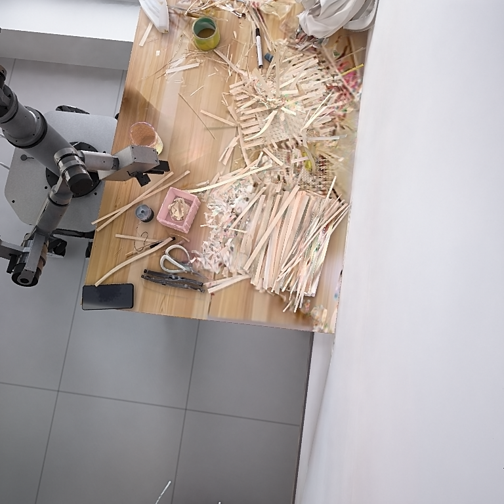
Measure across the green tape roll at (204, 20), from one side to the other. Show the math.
Real span ~ 8.5 cm
Opposite edges: (193, 36), (218, 29)
Span in the image = sqrt((218 - 193)**2 + (36 - 29)**2) = 26 px
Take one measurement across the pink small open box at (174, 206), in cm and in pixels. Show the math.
Real span ~ 10.6 cm
Opposite edges: (163, 202), (194, 215)
Span in the image = sqrt((194 - 163)**2 + (215 - 202)**2) = 34 px
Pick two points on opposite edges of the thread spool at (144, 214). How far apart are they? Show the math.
Real span ~ 5.8 cm
Opposite edges: (140, 204), (148, 221)
Span in the image = sqrt((148 - 140)**2 + (221 - 204)**2) = 19 px
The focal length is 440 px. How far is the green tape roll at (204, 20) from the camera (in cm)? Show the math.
Distance from the camera = focal length * real span / span in the image = 440 * 8.5 / 26 = 143.8 cm
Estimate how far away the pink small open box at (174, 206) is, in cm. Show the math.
Distance from the camera = focal length * real span / span in the image = 440 * 10.6 / 34 = 137.2 cm
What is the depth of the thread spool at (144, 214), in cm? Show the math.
Distance from the camera = focal length * real span / span in the image = 440 * 5.8 / 19 = 134.3 cm
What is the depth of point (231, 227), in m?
1.344
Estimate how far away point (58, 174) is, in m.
1.760
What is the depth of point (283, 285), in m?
1.294
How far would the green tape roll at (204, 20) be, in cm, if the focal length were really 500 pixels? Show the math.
Distance from the camera = focal length * real span / span in the image = 500 * 8.5 / 26 = 163.5 cm
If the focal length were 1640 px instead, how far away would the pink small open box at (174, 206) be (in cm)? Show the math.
Distance from the camera = focal length * real span / span in the image = 1640 * 10.6 / 34 = 511.3 cm
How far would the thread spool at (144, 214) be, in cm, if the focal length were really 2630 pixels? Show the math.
Distance from the camera = focal length * real span / span in the image = 2630 * 5.8 / 19 = 802.8 cm
